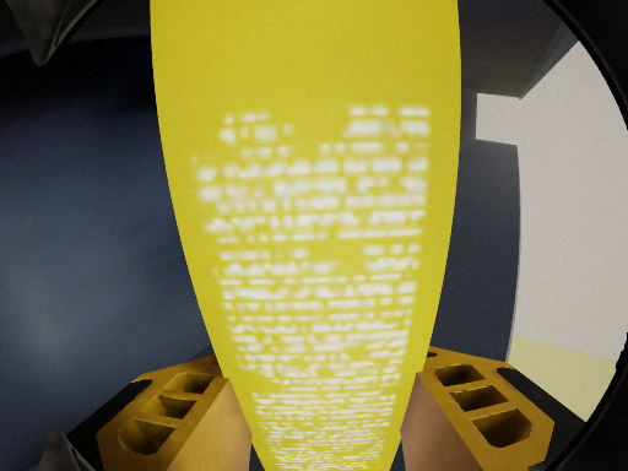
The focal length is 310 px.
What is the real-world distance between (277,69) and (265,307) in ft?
0.144

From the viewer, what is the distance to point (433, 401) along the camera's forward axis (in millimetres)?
56

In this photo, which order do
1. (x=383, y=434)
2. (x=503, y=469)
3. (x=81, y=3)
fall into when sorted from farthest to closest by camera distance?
(x=383, y=434), (x=503, y=469), (x=81, y=3)

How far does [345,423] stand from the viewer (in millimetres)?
79

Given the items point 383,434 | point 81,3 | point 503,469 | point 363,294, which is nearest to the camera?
point 81,3

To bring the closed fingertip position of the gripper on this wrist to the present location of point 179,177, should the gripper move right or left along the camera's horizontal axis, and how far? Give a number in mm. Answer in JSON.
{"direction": "left", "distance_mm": 26}

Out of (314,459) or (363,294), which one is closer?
(363,294)

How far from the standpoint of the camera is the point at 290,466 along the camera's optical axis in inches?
3.71

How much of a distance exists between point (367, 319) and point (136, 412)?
0.178ft

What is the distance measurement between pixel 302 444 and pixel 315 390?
33mm

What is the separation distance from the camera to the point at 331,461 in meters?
0.092

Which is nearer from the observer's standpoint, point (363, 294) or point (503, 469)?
point (503, 469)

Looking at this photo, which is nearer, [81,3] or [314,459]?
[81,3]

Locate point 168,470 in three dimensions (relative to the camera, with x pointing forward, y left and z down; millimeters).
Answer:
(37, 24, 39)

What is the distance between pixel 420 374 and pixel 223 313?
0.160ft

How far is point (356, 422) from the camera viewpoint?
0.258 ft

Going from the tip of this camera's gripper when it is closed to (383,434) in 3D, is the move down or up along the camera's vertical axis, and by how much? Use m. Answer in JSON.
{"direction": "down", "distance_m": 0.024}

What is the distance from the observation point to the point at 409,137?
0.046 metres

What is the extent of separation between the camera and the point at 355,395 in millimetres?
72

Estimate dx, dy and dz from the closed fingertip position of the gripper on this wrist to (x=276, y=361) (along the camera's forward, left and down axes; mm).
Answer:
(-28, 12, -11)

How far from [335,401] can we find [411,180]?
6.0 cm

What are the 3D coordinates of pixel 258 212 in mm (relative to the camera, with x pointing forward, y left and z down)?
(52, 9, -4)

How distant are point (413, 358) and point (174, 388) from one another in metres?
0.061

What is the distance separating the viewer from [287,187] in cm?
5.0

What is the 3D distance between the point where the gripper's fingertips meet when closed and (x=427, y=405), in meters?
0.042

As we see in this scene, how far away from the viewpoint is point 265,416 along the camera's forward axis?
78 millimetres

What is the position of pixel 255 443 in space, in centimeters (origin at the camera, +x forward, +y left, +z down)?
(8.6, 2.0, 7.0)
